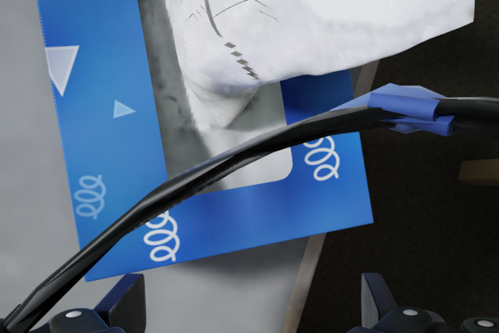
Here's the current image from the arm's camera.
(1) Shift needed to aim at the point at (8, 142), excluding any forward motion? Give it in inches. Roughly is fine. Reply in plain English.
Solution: The in-plane displacement between the gripper axis and the point at (8, 142) amounts to 5 inches to the left and 2 inches up.
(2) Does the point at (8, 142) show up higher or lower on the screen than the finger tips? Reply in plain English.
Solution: In the frame, the point at (8, 142) appears higher than the finger tips.
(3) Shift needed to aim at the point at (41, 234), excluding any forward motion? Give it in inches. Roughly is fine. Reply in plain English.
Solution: The in-plane displacement between the gripper axis and the point at (41, 234) amounts to 5 inches to the left and 0 inches up.
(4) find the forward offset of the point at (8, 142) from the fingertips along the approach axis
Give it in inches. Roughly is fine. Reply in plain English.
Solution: Only counting the approach direction, the point at (8, 142) is forward of the fingertip plane by 3 inches.
